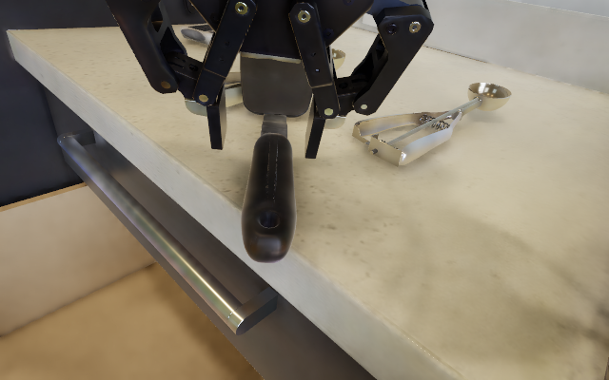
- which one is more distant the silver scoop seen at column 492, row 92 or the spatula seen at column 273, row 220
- The silver scoop, it's more distant.
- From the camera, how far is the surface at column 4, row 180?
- It's roughly 536mm from the lens.
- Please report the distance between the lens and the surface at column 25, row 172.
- Roughly 551mm.
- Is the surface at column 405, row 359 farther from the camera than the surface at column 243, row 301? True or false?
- False
